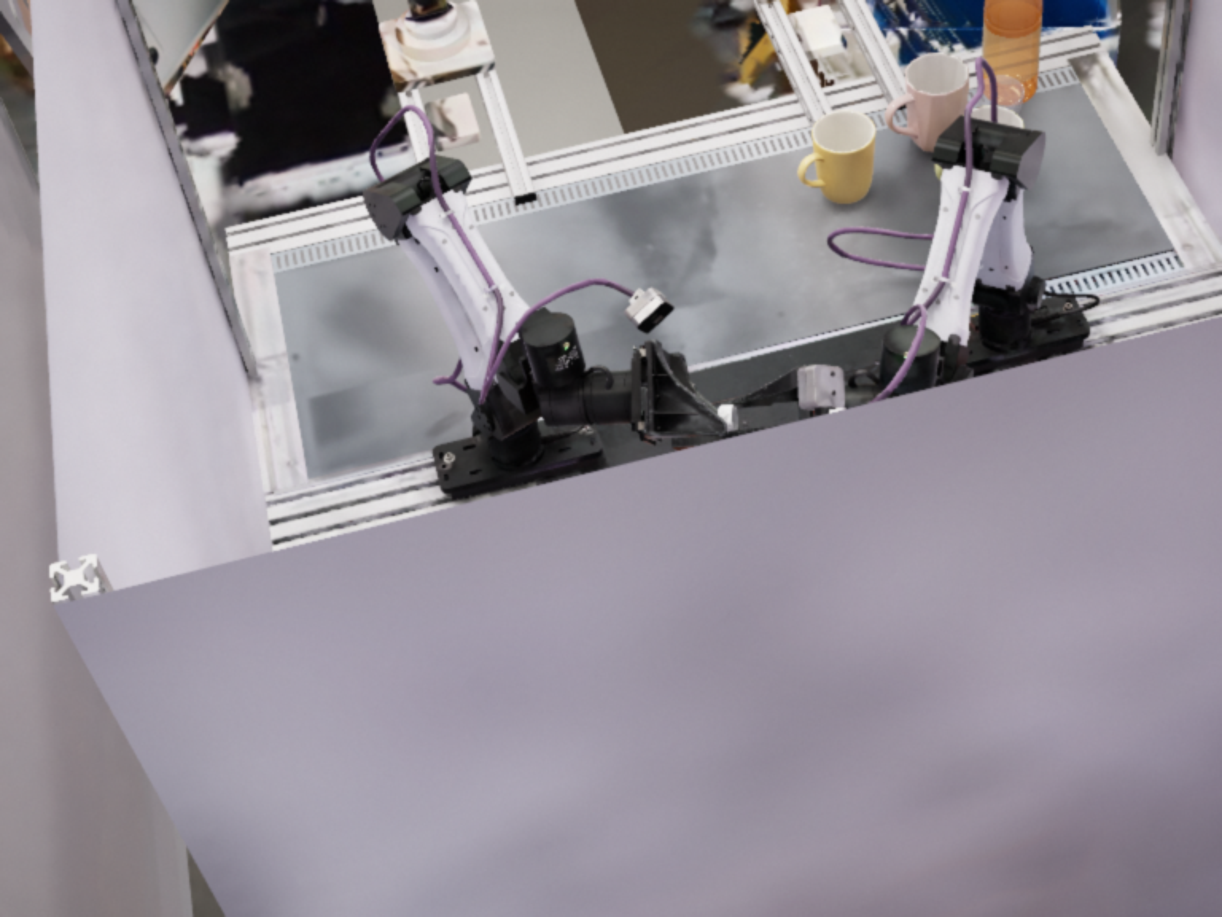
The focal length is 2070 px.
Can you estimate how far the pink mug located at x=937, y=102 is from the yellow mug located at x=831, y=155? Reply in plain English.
Going straight from the yellow mug located at x=831, y=155 to the pink mug located at x=937, y=102 covers 0.17 meters.
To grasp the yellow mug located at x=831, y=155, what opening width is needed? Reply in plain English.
The yellow mug located at x=831, y=155 is approximately 0.08 meters in width.
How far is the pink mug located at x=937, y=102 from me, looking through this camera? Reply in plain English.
Seen from the camera, the pink mug located at x=937, y=102 lies at a depth of 2.69 meters.
